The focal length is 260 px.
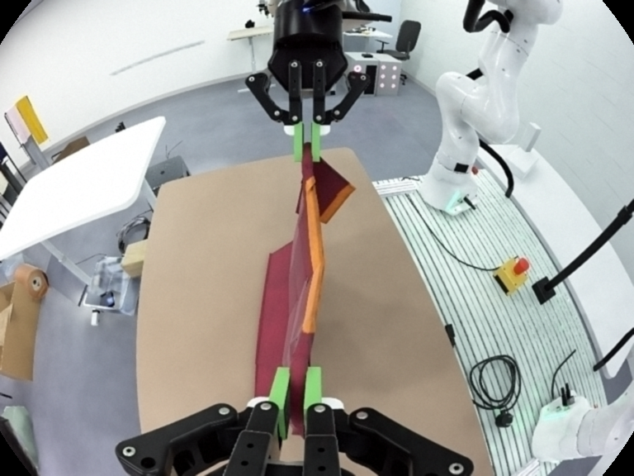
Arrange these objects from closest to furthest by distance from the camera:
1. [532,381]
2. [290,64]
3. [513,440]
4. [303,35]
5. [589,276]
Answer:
[303,35], [290,64], [513,440], [532,381], [589,276]

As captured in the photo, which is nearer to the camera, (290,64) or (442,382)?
(290,64)

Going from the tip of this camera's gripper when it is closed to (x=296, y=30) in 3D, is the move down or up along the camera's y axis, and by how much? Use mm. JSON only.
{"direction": "up", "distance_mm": 285}

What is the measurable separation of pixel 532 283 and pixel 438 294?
1.158 feet

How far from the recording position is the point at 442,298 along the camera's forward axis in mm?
580

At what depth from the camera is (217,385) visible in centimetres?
36.5

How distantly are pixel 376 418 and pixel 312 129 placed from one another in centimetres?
24.5

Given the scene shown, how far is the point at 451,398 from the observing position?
0.34 meters

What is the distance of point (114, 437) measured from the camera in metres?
0.82

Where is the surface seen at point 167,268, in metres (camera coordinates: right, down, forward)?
(-0.334, 0.067, 0.501)

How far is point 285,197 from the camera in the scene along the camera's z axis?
24.46 inches

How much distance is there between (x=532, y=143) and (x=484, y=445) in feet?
4.33

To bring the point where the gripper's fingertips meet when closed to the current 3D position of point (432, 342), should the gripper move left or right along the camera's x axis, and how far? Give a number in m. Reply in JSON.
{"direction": "right", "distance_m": 0.222}

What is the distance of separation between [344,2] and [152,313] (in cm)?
60.1

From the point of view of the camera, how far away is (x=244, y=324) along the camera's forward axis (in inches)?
17.09

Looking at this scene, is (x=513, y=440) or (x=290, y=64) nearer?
(x=290, y=64)

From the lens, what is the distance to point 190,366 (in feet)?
1.25

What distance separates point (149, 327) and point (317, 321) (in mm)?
340

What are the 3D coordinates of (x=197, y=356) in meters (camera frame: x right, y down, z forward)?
(-0.215, 0.214, 0.393)

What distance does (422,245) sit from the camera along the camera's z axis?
67.5 centimetres

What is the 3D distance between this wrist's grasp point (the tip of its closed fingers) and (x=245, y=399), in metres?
0.30

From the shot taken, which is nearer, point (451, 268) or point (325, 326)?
point (325, 326)

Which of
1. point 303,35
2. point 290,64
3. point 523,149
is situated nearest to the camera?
point 303,35

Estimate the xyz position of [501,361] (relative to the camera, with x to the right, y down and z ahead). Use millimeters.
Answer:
(459, 307, 468)

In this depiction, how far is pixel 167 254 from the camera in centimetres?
52.3

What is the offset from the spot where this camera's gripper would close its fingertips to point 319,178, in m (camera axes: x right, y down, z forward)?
(0.014, -0.169, 0.194)

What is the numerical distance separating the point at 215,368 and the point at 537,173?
1524 mm
